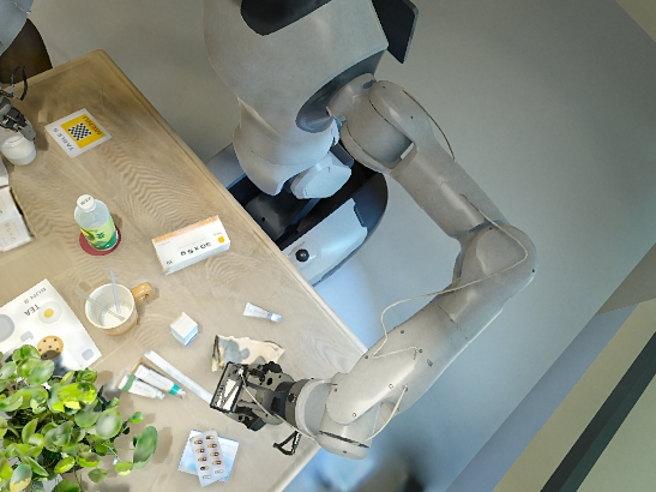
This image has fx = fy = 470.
Can you see whether the green potted plant @ (x=58, y=430) or the long white wrapped straw @ (x=208, y=396) is farther from the camera?
Answer:
The long white wrapped straw
Estimate how far from the lens the yellow menu card @ (x=80, y=139) is. A rough figure will do.
Answer:
47 inches
Compute the depth of the spot at (x=477, y=292) in camera coordinates. A rough figure will do.
Answer:
27 inches
